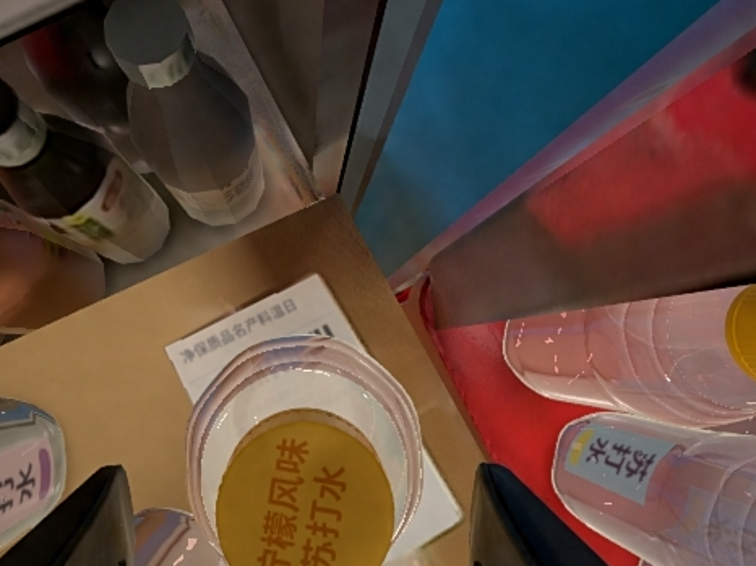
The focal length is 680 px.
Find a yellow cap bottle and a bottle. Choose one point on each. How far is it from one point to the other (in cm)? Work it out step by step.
Yellow cap bottle: pixel (701, 519), depth ≈ 22.0 cm
Bottle: pixel (51, 151), depth ≈ 29.0 cm
Gap in the image plane ≈ 27.0 cm
Depth gap = 29.0 - 22.0 = 7.0 cm
Distance = √(gap in the image plane² + depth gap²) = √(27.0² + 7.0²) = 27.9 cm
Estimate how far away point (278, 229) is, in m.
0.32
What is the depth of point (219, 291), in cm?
31.5
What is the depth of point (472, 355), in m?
0.37
